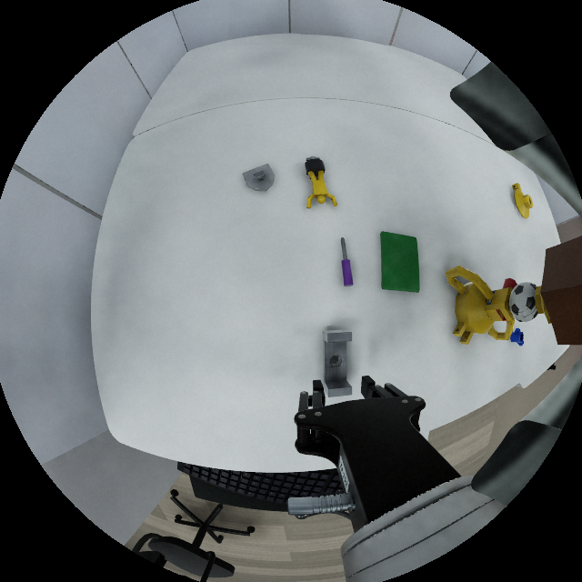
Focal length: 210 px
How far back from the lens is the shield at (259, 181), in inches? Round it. 10
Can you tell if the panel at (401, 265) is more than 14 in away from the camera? no
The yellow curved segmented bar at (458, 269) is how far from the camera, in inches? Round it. 8
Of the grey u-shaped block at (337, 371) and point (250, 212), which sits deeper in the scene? point (250, 212)
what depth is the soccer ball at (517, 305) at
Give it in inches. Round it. 5
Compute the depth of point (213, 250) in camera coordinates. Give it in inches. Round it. 9
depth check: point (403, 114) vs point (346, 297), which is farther point (403, 114)
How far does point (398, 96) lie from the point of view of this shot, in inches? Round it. 11
